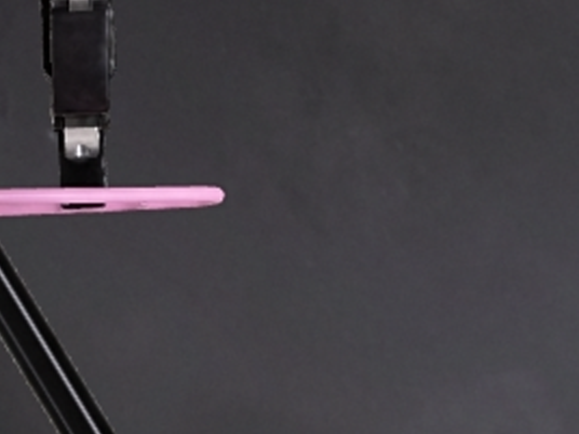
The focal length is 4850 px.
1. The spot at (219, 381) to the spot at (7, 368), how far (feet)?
The distance from the spot at (219, 381) to the spot at (7, 368) is 0.4 ft.
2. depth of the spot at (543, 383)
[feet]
Judging by eye, the spot at (543, 383) is 9.6 ft from the camera.
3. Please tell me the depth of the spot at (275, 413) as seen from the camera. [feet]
The z-distance from the camera to the spot at (275, 413) is 9.6 ft.
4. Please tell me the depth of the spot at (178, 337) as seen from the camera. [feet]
The spot at (178, 337) sits 9.6 ft from the camera.
